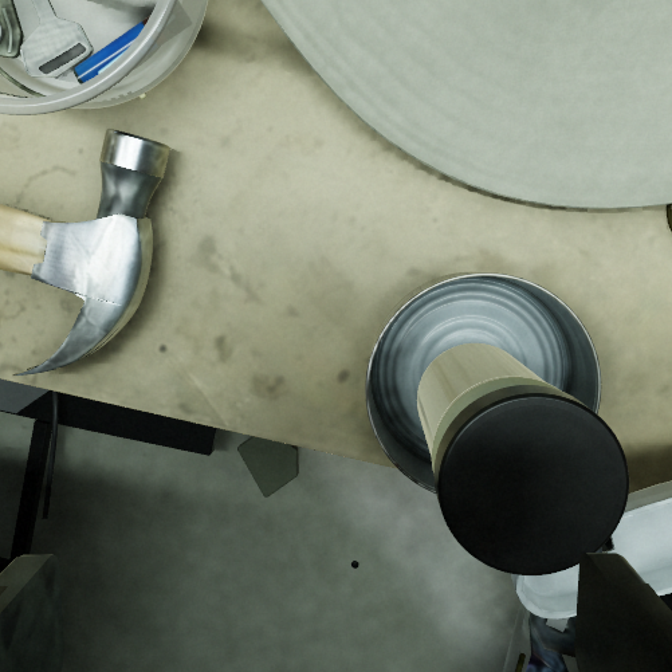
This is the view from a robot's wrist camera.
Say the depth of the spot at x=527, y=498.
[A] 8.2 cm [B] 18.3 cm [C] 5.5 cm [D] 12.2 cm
[B]

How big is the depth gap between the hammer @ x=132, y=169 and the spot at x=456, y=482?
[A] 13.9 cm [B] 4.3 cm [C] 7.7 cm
[C]

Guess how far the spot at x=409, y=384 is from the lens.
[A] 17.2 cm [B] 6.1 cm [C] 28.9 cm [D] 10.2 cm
[C]

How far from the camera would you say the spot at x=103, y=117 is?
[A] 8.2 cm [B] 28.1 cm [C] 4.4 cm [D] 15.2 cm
[B]

